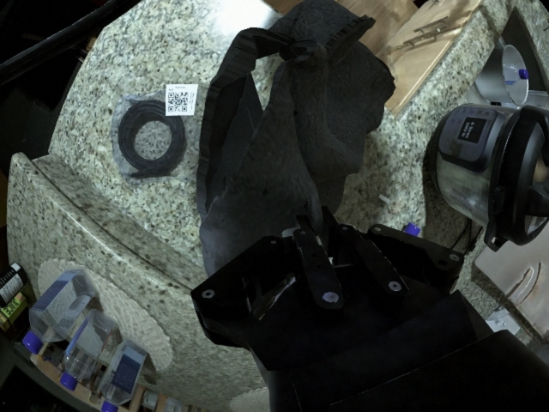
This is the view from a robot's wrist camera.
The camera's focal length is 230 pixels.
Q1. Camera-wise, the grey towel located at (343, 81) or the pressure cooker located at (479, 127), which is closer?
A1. grey towel

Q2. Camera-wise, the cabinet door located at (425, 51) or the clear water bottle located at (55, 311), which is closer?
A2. clear water bottle

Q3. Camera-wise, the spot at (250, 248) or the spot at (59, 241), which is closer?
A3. spot at (250, 248)

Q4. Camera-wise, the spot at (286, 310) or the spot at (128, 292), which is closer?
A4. spot at (286, 310)

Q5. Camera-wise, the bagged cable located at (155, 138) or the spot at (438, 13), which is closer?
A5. bagged cable located at (155, 138)

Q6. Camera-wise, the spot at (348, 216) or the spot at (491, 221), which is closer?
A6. spot at (491, 221)

